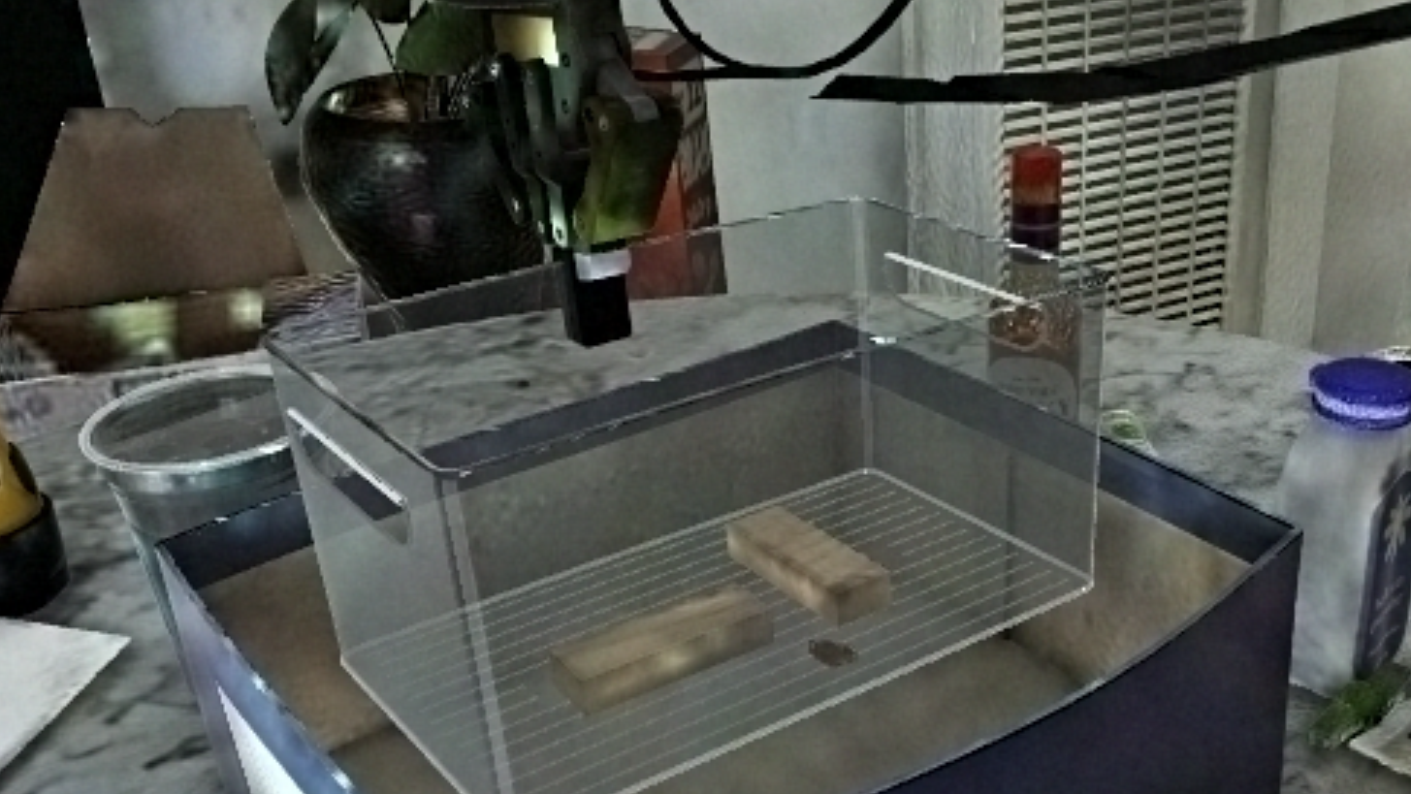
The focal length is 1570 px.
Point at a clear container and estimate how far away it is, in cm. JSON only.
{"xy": [592, 623], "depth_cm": 45.6}
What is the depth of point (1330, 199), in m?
2.134
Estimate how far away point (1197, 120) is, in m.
1.786
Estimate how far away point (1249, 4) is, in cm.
175.7
